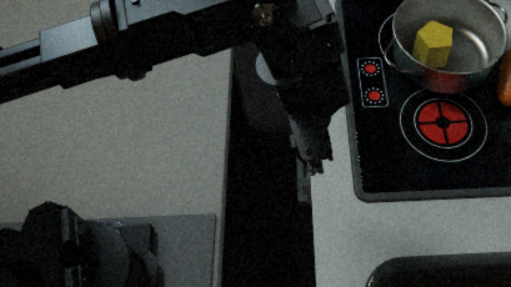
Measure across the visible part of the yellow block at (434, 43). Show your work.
True size: about 3.8 cm
Opposite edges: (416, 38), (450, 49)
Apparent size = sqrt((450 - 416)^2 + (49 - 38)^2) = 36 px
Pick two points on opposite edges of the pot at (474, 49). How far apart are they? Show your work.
True size: about 11.7 cm
Opposite edges: (392, 22), (499, 58)
Apparent size = sqrt((499 - 392)^2 + (58 - 22)^2) = 113 px
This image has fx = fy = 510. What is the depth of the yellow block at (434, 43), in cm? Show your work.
Distance from the camera = focal length * true size / apparent size = 510 * 3.8 / 36 = 53.8 cm
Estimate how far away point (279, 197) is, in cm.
109.0
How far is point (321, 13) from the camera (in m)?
0.302
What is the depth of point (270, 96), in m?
1.242
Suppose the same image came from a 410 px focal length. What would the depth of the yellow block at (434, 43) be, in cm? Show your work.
Distance from the camera = focal length * true size / apparent size = 410 * 3.8 / 36 = 43.3 cm
